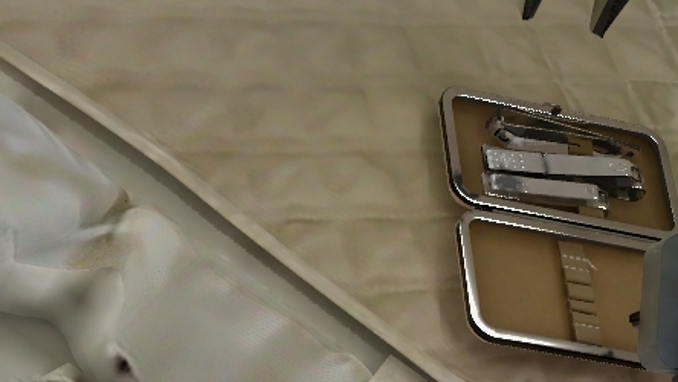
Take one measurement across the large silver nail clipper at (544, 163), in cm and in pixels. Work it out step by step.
Physical size: about 7.2 cm
Opposite edges: (481, 151), (644, 183)
Size in the image = sqrt((644 - 481)^2 + (183 - 151)^2) = 166 px
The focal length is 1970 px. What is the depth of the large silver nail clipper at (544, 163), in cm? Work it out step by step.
Distance from the camera = focal length * physical size / size in the image = 1970 * 7.2 / 166 = 85.4 cm
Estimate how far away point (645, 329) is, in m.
0.61
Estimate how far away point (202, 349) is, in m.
0.72
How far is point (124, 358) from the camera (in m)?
0.70
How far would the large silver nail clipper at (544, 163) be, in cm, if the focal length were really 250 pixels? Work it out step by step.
Distance from the camera = focal length * physical size / size in the image = 250 * 7.2 / 166 = 10.8 cm
